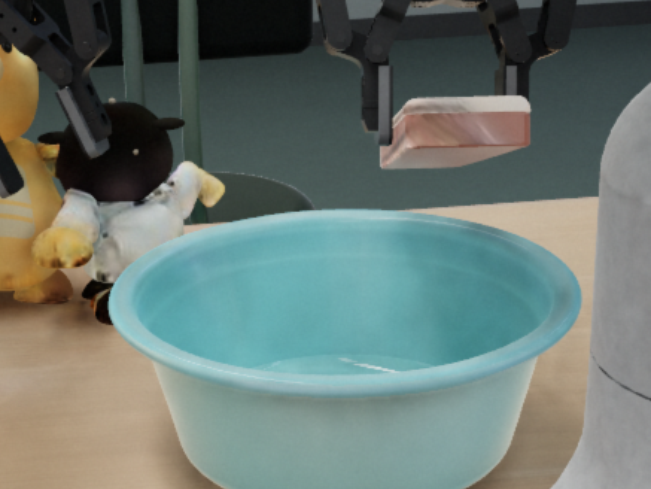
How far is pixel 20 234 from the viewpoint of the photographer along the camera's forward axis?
36.78 inches

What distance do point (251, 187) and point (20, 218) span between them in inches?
36.42

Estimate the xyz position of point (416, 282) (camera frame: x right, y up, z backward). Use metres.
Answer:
(0.052, -0.022, -0.848)

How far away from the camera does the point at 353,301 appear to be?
0.86m

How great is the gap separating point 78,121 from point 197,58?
695 millimetres

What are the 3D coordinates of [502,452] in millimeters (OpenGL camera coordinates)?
(88, -104, -741)

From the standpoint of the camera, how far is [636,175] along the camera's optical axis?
0.48 metres

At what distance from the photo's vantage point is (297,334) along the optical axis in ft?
2.81

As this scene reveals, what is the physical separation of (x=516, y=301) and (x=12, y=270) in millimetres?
338

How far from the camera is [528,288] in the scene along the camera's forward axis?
786 millimetres

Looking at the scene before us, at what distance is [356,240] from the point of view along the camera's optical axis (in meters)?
0.85

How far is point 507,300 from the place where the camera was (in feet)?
2.64

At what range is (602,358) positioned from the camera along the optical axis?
0.52 meters

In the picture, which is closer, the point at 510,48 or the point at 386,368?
the point at 510,48

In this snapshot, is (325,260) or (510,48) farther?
(325,260)

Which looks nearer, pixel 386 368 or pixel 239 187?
pixel 386 368

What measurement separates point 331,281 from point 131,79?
61.2 cm
